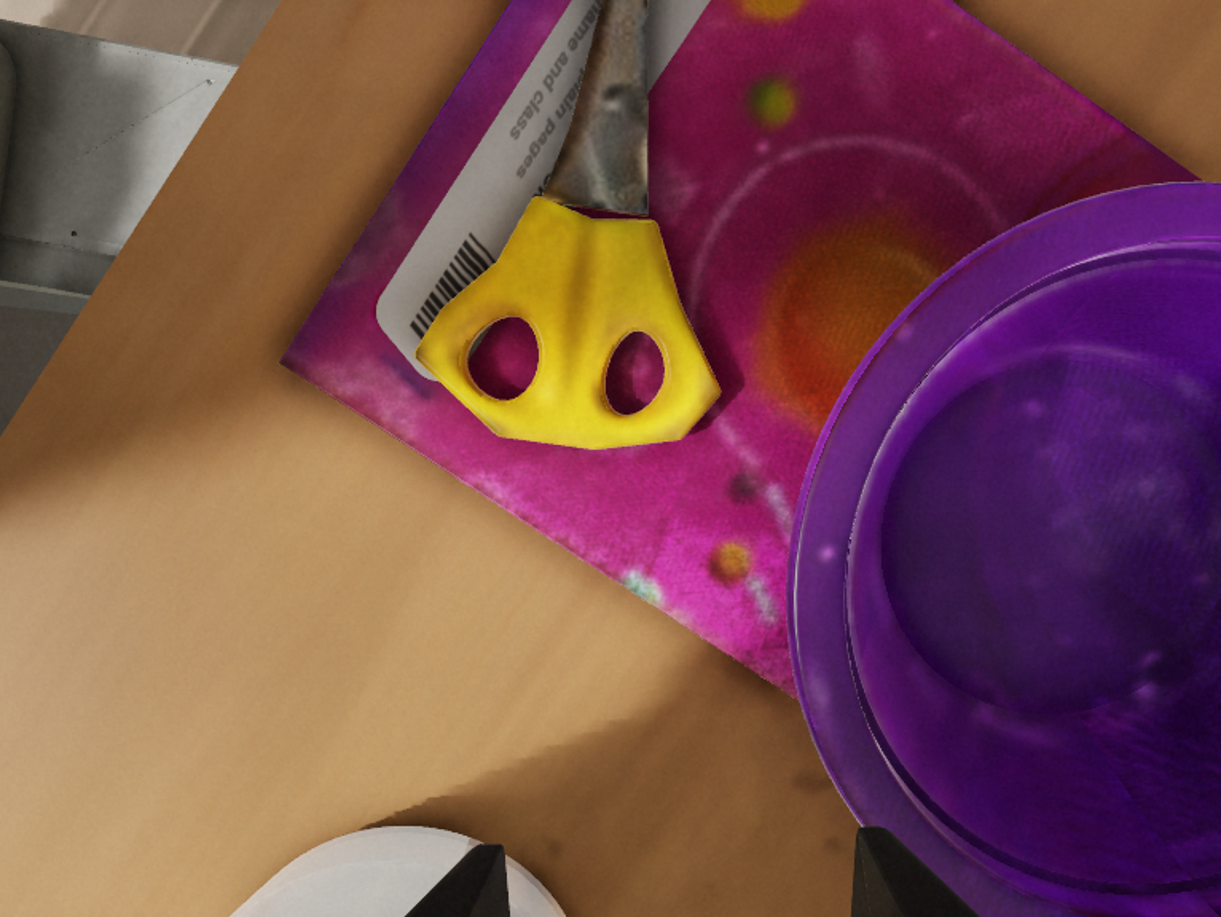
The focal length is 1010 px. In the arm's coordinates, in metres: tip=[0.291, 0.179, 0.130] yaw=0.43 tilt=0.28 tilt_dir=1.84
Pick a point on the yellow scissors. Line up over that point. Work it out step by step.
Yellow scissors: at (566, 305)
Going straight down, the gripper lands at: (650, 585)
Gap right in the image ≈ -0.020 m
Gap up in the image ≈ 0.072 m
Image right, in the arm's axes = (cos(yaw), sin(yaw)) = (cos(0.43), sin(0.43)) = (0.909, 0.417)
Image up, in the arm's axes = (-sin(yaw), cos(yaw)) = (-0.417, 0.909)
Move = gap right * image right + gap up * image up = -0.020 * (0.909, 0.417) + 0.072 * (-0.417, 0.909) = (-0.048, 0.057) m
Goal = tip + move = (0.291, 0.179) + (-0.048, 0.057) = (0.243, 0.236) m
Distance to move = sqrt((-0.048)^2 + 0.057^2) = 0.075 m
Lined up already (within 0.02 m)? 0.075 >= 0.02, so no
